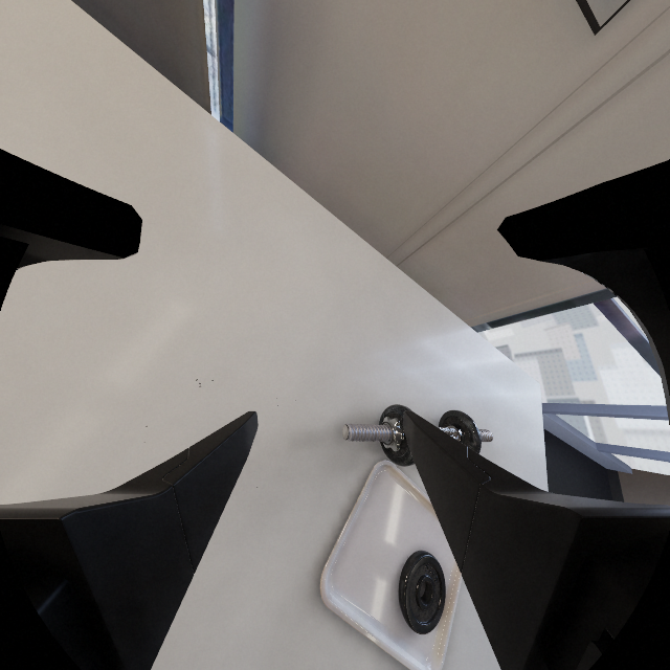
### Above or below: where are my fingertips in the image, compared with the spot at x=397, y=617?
above

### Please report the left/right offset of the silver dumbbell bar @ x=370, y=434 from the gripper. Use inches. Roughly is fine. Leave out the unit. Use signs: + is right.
2

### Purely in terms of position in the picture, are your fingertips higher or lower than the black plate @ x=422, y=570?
higher

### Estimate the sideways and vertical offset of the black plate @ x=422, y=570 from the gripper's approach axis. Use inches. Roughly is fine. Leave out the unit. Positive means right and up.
(6, -15)

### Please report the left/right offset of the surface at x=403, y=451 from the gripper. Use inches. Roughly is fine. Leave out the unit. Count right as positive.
4

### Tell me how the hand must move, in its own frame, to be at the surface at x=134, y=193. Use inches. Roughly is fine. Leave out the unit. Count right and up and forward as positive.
(-12, 8, 10)

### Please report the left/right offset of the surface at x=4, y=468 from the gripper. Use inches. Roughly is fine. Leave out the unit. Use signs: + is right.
-12

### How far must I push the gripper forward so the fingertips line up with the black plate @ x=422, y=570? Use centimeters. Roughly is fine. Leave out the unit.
13

